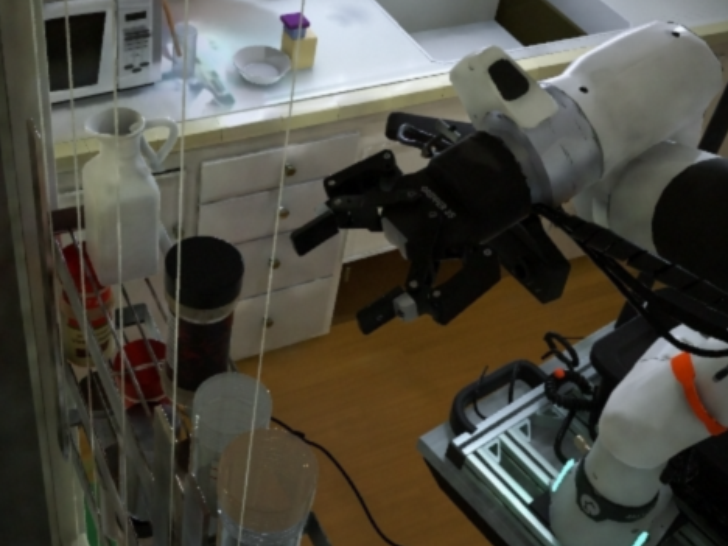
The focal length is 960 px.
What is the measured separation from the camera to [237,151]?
226.7cm

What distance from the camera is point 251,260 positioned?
100.31 inches

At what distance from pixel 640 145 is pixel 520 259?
0.404 ft

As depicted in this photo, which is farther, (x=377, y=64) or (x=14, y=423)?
(x=377, y=64)

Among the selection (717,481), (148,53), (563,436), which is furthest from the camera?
(148,53)

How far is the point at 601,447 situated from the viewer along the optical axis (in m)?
1.405

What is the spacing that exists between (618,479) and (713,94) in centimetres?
78.6

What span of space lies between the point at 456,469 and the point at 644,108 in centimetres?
104.3

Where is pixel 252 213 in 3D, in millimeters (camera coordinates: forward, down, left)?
(2427, -150, 282)

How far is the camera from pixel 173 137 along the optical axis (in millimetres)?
678

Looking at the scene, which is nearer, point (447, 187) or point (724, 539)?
point (447, 187)

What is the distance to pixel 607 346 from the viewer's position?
1647 millimetres

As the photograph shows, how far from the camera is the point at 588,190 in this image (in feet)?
2.539

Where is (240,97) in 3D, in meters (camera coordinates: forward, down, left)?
(2.257, -0.416, 0.293)

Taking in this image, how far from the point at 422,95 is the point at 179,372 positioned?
186.8 cm

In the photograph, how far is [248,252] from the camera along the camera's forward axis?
99.23 inches

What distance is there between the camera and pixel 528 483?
163.7 cm
